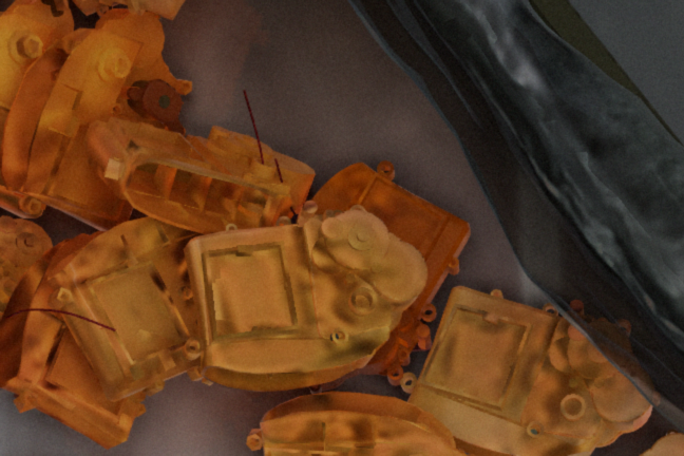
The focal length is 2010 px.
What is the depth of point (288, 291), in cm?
86.4
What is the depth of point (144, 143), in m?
0.899
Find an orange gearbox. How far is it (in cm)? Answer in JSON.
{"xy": [262, 306], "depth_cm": 86.3}
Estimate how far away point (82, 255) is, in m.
0.856
